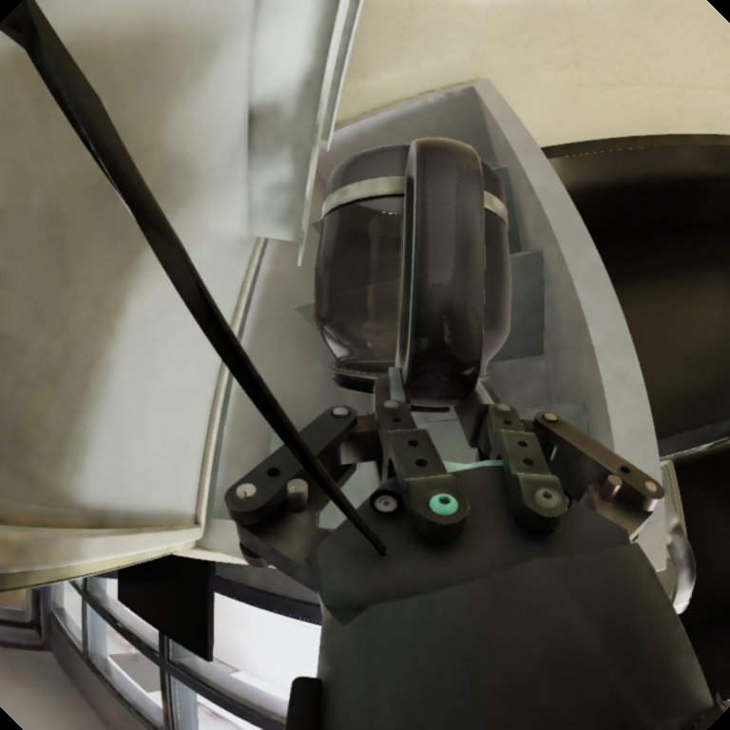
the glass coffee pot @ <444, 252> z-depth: 0.126 meters
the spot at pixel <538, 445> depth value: 0.094 meters
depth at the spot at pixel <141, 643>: 1.004 meters
